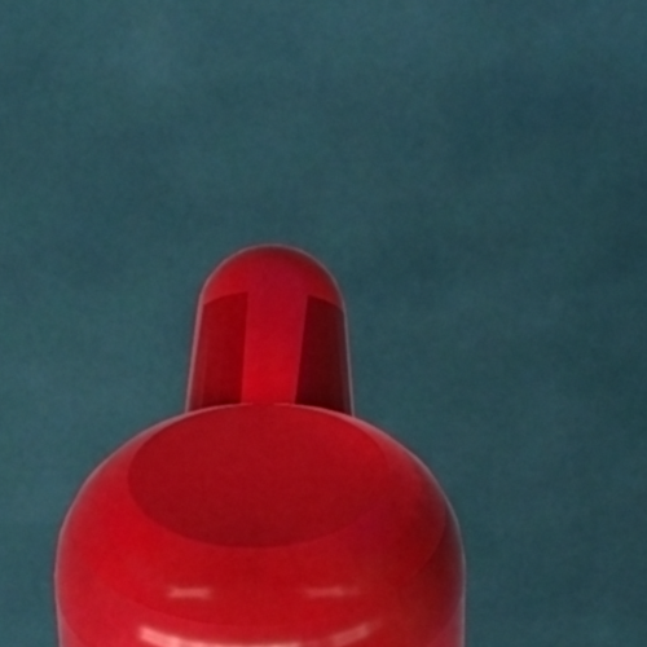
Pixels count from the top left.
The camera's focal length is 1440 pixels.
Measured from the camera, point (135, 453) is 9.5 centimeters away.
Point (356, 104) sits 19.0 centimeters from the camera.
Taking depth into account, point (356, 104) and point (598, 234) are 3.8 centimeters apart.
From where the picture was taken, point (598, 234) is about 19.7 centimeters away.
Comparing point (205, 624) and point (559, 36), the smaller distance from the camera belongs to point (205, 624).
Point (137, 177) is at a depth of 19.5 centimeters.
